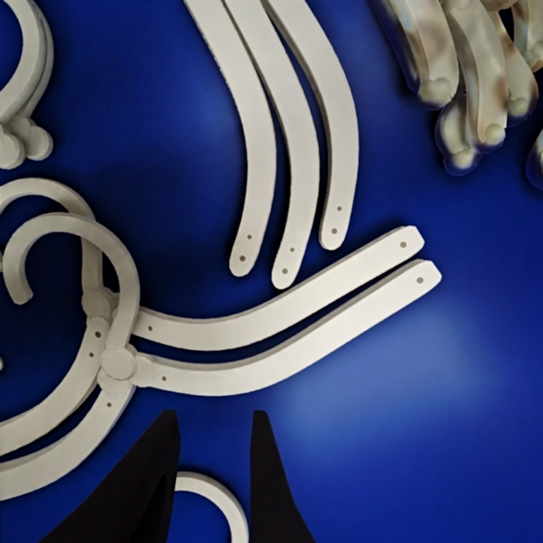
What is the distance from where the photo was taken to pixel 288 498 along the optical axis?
0.232ft

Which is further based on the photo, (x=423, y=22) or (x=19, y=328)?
(x=19, y=328)

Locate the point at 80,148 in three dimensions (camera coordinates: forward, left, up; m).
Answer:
(0.159, 0.077, 0.050)

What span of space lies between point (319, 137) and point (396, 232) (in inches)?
1.93

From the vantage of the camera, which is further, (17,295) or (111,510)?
(17,295)

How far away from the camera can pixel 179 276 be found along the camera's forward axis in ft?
0.535

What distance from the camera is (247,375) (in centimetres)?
15.6

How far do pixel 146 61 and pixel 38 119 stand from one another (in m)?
0.049

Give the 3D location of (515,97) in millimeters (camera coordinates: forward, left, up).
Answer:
(146, -91, 65)

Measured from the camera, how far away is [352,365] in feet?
0.545

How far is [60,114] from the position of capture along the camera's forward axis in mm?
158

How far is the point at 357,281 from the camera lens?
152 millimetres

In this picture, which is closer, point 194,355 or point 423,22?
point 423,22

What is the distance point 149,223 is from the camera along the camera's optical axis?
16.1cm

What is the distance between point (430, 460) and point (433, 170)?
123mm

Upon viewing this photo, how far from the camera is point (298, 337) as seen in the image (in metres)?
0.162

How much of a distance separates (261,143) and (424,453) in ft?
0.479
